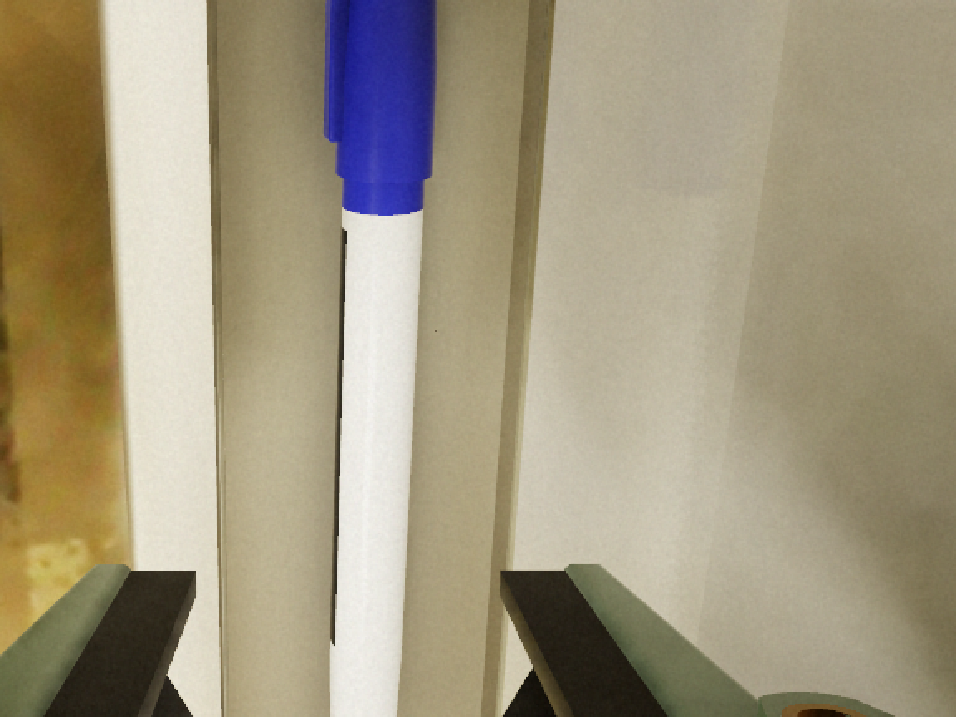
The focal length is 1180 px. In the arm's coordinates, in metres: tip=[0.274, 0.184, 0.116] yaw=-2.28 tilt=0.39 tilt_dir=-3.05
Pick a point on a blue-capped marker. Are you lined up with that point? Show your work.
Blue-capped marker: at (389, 191)
Where the gripper would land: (237, 446)
Offset right in the image ≈ 0.021 m
Offset up in the image ≈ 0.043 m
Image right, in the arm's axes = (cos(yaw), sin(yaw)) = (cos(-2.28), sin(-2.28)) = (-0.651, -0.759)
Image up, in the arm's axes = (-sin(yaw), cos(yaw)) = (0.759, -0.651)
Move = offset right × image right + offset up × image up = 0.021 × (-0.651, -0.759) + 0.043 × (0.759, -0.651) = (0.019, -0.044) m
Target = tip + move = (0.274, 0.184) + (0.019, -0.044) = (0.293, 0.140) m
Length of the move = √(0.019² + (-0.044)²) = 0.048 m
Lined up (within 0.02 m)? 0.048 ≥ 0.02, so no
